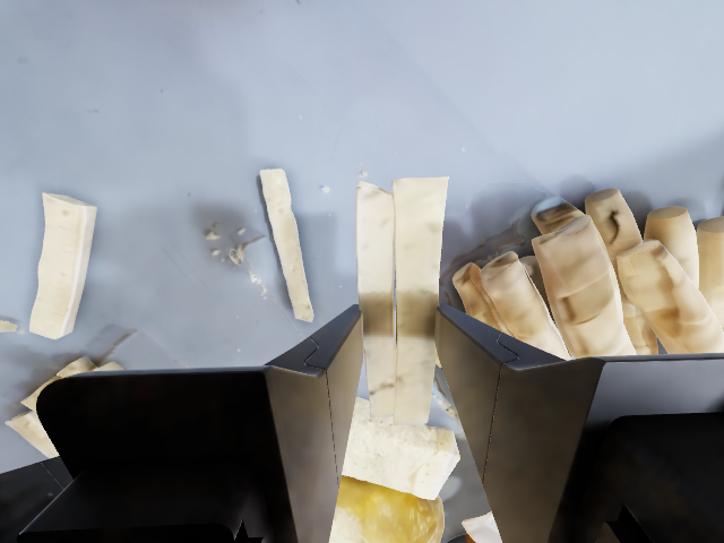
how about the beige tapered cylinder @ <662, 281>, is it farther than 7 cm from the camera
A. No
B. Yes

B

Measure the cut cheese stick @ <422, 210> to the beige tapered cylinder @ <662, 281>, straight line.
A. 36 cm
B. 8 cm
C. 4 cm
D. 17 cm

D

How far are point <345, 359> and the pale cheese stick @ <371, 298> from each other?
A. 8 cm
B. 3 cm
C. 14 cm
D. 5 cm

B

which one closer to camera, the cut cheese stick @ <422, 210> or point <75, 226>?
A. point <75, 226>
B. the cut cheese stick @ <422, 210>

B

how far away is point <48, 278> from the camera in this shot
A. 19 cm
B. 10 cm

A

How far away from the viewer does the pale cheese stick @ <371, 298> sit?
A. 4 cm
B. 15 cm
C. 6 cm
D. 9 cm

D

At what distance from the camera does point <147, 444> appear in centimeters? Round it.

4 cm

